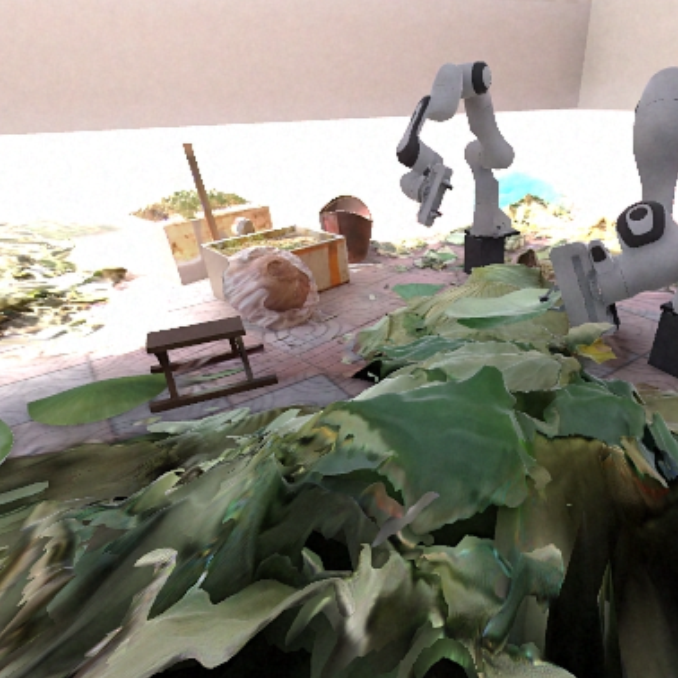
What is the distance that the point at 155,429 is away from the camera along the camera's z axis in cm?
137.3

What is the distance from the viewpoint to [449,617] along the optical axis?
0.484 m

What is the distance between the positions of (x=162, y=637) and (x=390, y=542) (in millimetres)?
256

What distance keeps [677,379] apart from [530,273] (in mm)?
653

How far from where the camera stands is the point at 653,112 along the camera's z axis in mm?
890

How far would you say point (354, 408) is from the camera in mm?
735

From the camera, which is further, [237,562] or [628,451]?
[628,451]

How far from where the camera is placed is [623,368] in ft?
4.517

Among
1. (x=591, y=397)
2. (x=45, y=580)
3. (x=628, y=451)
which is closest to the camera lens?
(x=45, y=580)

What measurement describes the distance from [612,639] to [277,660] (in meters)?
0.399

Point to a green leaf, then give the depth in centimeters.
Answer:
[79, 402], 154.9 centimeters

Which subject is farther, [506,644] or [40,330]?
[40,330]

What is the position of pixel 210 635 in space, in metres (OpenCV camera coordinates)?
(-0.116, 0.283, 0.441)

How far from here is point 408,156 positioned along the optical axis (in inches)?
65.83

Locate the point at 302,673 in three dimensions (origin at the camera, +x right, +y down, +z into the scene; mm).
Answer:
(-36, 361, 477)

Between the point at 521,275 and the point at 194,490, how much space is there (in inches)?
56.04

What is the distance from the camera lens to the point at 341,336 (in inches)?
71.76

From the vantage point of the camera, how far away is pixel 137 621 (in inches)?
18.22
